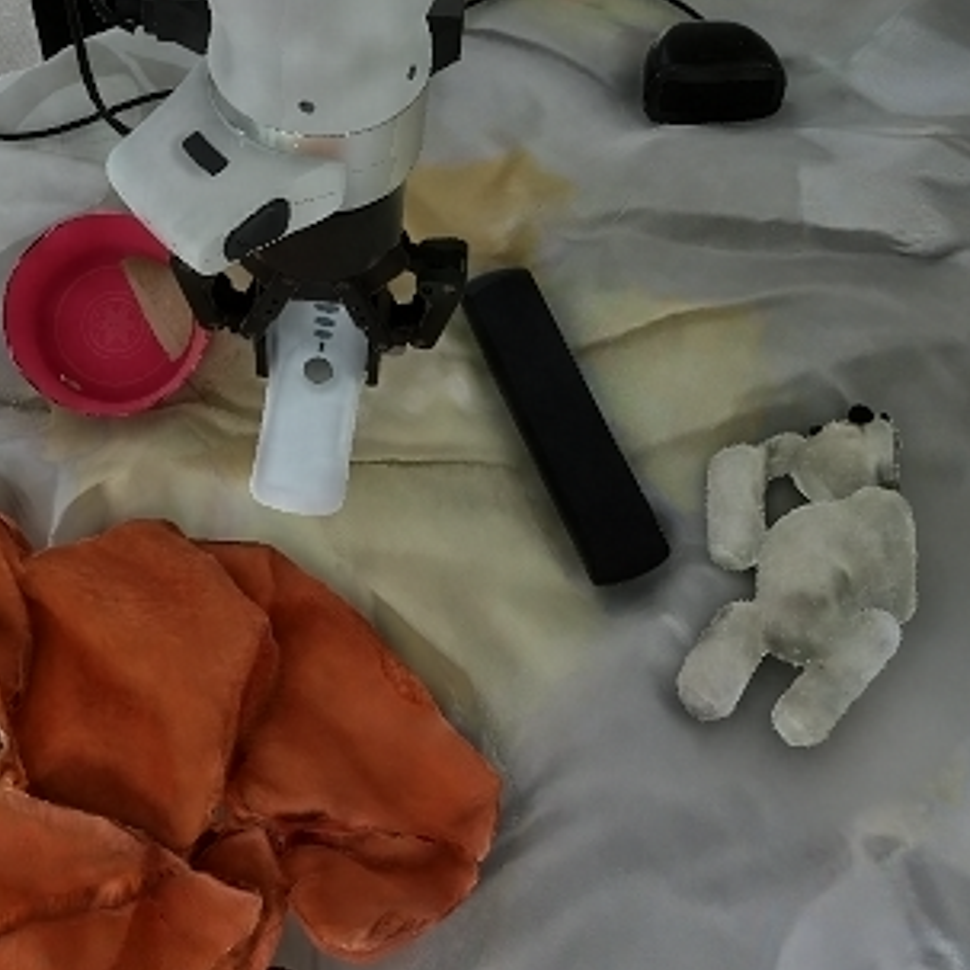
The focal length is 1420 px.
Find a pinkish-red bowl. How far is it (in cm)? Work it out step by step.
Pixel: (81, 270)
Opposite edges: (55, 227), (139, 409)
Span in pixels = √((139 - 55)² + (409 - 227)²) = 200 px
Actual span ≈ 11.6 cm
Depth = focal length · actual span / span in pixels = 1420 · 11.6 / 200 = 82.4 cm
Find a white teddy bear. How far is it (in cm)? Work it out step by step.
Pixel: (843, 536)
Opposite edges: (783, 739), (830, 423)
Span in pixels = √((830 - 783)² + (739 - 423)²) = 319 px
Actual span ≈ 18.5 cm
Depth = focal length · actual span / span in pixels = 1420 · 18.5 / 319 = 82.4 cm
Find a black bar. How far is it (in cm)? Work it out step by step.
Pixel: (590, 513)
Opposite edges: (485, 272), (638, 579)
Span in pixels = √((638 - 485)² + (579 - 272)²) = 343 px
Actual span ≈ 21.2 cm
Depth = focal length · actual span / span in pixels = 1420 · 21.2 / 343 = 87.8 cm
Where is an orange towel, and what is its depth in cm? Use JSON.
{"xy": [334, 741], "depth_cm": 74.5}
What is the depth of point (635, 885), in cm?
72.7
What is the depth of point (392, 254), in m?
0.648
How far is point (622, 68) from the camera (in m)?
1.015
